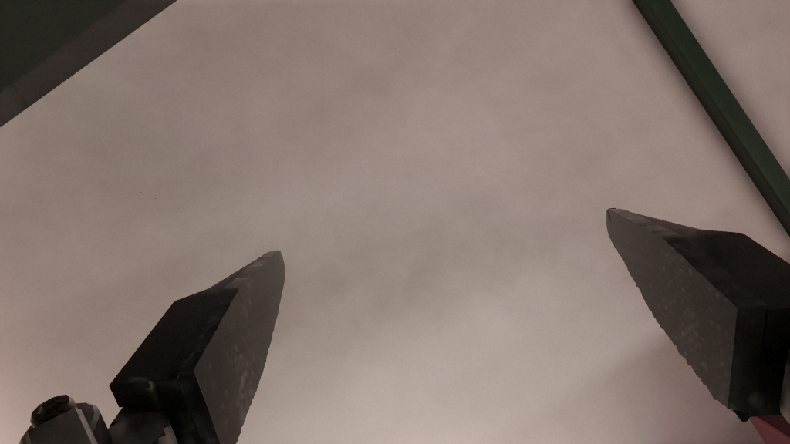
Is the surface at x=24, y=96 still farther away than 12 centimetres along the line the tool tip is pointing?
no
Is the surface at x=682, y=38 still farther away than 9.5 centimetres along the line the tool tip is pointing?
no
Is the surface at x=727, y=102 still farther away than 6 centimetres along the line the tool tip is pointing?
no
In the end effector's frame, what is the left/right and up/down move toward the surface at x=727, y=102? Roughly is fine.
0.10 metres to the right / 0.03 metres up
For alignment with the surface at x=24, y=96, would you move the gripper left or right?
left
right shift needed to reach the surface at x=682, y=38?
yes
